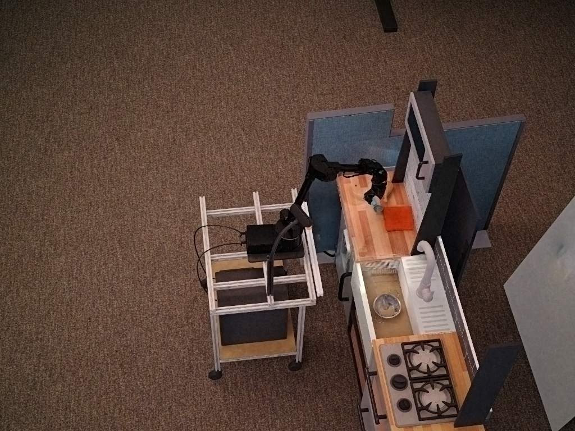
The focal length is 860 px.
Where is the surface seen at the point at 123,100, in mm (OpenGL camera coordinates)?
(-808, 570, -4221)

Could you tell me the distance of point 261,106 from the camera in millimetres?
4218

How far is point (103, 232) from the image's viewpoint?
373.6cm

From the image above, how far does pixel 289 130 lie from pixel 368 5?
1037 mm

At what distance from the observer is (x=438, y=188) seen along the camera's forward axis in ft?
9.039

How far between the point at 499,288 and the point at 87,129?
2.046m

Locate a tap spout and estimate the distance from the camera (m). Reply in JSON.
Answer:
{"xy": [429, 269], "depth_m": 2.818}

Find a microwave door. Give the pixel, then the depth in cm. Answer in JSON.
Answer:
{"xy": [412, 113], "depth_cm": 287.5}

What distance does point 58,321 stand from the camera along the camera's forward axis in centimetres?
346.4

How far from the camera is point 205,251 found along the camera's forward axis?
3021 millimetres

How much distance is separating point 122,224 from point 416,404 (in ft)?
5.439

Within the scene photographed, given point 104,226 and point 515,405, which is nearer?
point 515,405

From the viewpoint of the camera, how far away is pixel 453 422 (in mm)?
2675

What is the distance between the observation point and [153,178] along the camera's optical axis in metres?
3.924

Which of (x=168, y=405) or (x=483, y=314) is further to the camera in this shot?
(x=483, y=314)

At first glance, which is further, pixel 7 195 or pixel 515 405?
pixel 7 195

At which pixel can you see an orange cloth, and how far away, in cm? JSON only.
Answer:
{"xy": [392, 215], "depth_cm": 315.1}

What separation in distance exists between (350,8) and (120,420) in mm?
2597

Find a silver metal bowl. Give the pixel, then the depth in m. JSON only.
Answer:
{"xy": [387, 298], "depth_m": 3.047}

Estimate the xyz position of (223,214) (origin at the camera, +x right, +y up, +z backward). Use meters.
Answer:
(-0.237, 0.005, -3.179)

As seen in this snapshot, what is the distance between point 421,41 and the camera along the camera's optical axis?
14.874ft
